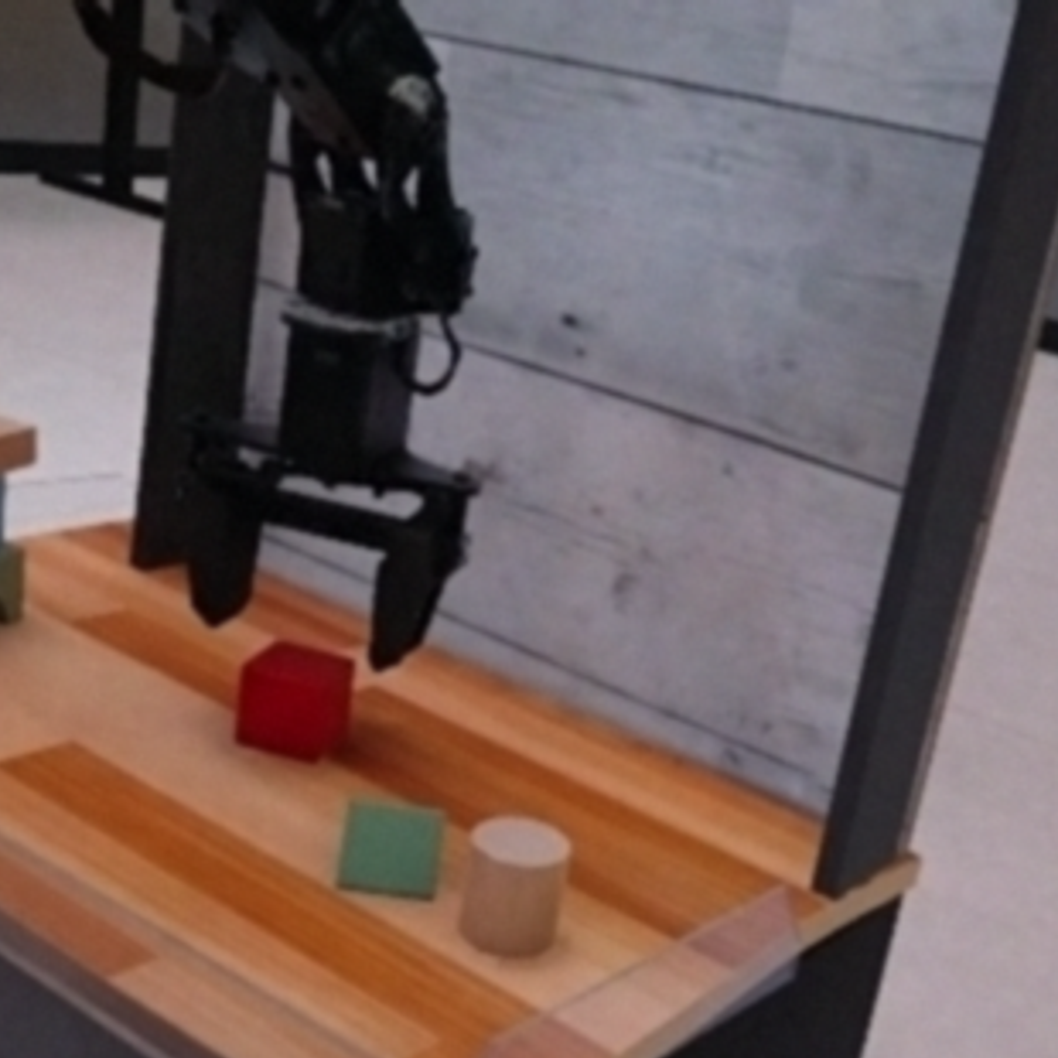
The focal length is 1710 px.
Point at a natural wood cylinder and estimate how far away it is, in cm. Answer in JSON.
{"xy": [506, 858], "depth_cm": 46.8}
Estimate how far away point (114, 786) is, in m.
0.533
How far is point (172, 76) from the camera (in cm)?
43.6
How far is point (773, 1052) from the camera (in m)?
0.535
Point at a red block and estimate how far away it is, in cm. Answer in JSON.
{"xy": [295, 701], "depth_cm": 56.2}
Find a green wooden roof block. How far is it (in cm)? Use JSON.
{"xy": [387, 837], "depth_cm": 50.3}
